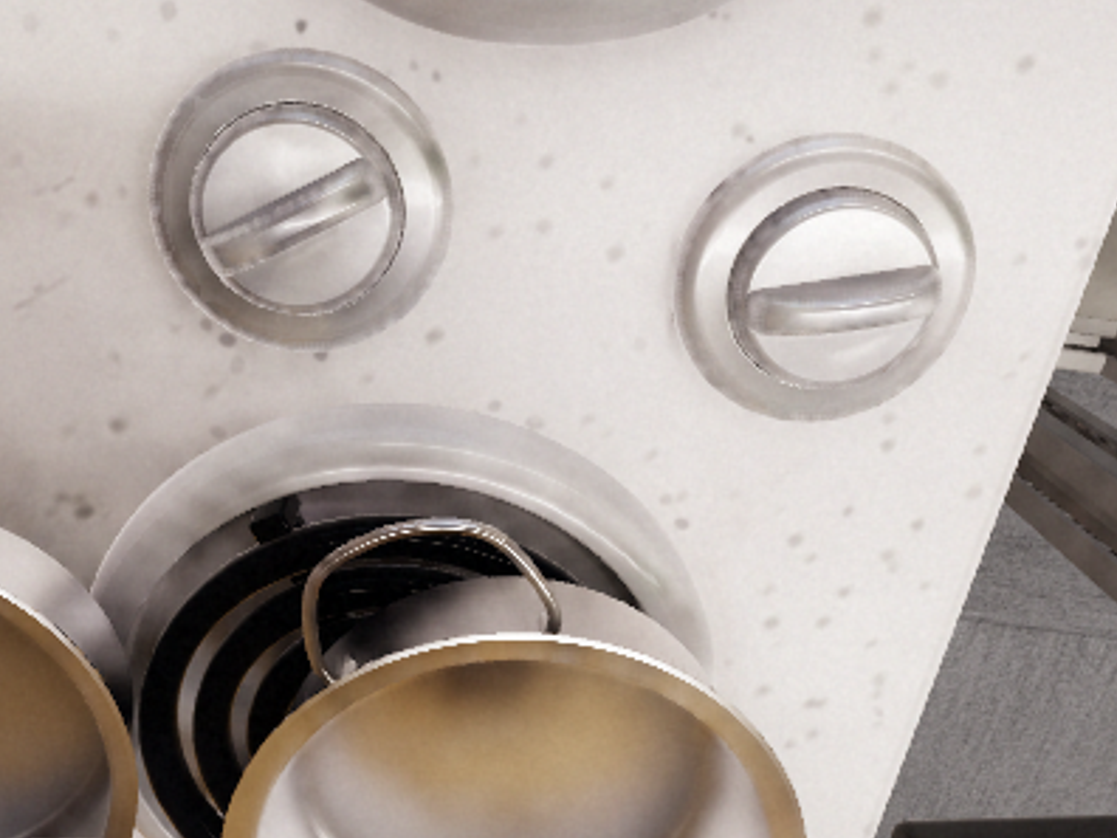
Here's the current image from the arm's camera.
Prompt: What's the minimum gripper opening that fits around the dial at (861, 303)? Tell me briefly.
Response: Somewhere near 0.034 m.

Prompt: Find the depth of the dial at (861, 303). Tell me briefly.
Response: Its depth is about 0.151 m.

